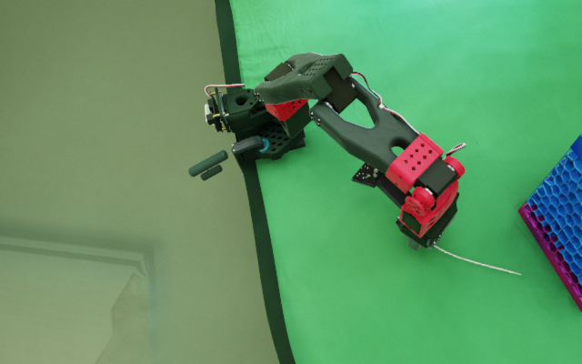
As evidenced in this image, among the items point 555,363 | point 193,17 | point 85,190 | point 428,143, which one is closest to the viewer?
point 428,143

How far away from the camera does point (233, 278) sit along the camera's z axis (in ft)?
5.186

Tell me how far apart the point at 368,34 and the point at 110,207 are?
106.1 cm

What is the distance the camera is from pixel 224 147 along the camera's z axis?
1762 mm

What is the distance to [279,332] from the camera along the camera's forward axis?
716 millimetres

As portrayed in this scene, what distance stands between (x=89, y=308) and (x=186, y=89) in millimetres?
692

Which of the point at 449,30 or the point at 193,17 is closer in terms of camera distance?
the point at 449,30

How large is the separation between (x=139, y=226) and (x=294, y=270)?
1.016 m

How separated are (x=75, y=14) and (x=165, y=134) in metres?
0.626

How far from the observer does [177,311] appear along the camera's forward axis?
1565 millimetres

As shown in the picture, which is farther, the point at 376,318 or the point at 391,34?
the point at 391,34

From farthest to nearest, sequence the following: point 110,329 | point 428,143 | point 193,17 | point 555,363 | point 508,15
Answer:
point 193,17 > point 110,329 > point 508,15 > point 555,363 > point 428,143

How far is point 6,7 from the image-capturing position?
2163mm

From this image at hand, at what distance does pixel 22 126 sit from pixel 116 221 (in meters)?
0.492

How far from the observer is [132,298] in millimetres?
1600

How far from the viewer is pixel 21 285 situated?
1669 mm

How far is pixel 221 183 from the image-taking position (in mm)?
1711

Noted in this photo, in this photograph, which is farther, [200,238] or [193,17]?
[193,17]

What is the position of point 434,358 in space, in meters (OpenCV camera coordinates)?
(0.162, 0.199, 0.701)

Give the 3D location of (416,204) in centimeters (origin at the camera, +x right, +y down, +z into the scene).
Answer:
(12.1, 2.1, 59.7)

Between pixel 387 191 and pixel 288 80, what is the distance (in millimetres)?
160

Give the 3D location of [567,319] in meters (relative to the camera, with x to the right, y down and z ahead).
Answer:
(0.310, 0.154, 0.697)

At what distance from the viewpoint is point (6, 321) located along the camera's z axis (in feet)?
5.342
